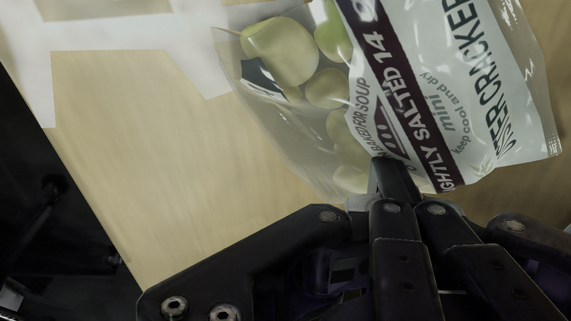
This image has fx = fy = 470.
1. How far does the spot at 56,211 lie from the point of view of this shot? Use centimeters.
159.1 centimeters
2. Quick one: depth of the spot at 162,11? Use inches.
5.7 inches
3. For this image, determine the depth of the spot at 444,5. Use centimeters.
12.9 centimeters
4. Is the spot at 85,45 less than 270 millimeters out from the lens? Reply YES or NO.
YES
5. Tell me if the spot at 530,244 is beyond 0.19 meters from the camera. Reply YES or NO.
NO
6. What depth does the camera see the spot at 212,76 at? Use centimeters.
16.3 centimeters
